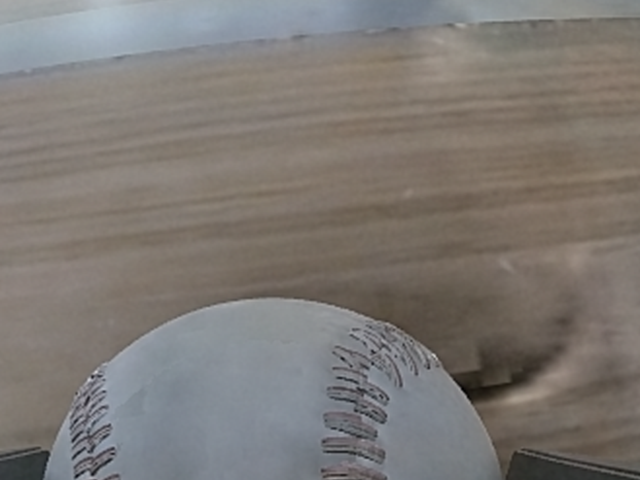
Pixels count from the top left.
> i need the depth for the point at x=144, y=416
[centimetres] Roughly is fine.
Approximately 9 centimetres.
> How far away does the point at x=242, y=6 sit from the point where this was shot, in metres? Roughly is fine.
0.20 metres, roughly.
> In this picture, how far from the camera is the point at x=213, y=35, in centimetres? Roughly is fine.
20 centimetres.
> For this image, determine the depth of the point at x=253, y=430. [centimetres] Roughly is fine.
The camera is 9 centimetres from the point at x=253, y=430.
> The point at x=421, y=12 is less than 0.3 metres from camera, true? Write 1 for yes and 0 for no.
1
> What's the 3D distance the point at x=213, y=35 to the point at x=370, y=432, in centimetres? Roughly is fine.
Looks like 14 centimetres.
